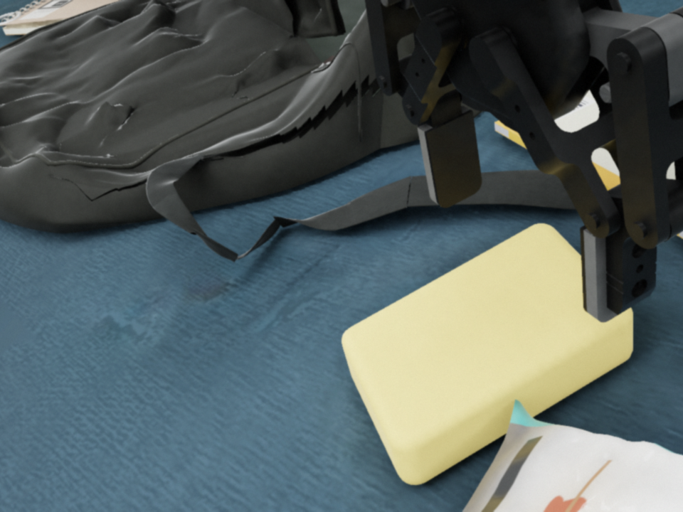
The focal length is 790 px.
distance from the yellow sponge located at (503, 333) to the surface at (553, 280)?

35 mm

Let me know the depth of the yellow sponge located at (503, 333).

293 mm

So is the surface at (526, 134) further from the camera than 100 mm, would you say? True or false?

true

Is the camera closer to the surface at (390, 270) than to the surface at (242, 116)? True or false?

true

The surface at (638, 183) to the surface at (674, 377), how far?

121 mm

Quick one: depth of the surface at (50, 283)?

435 mm

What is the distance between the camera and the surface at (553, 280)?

310 mm

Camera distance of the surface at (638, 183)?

203 mm

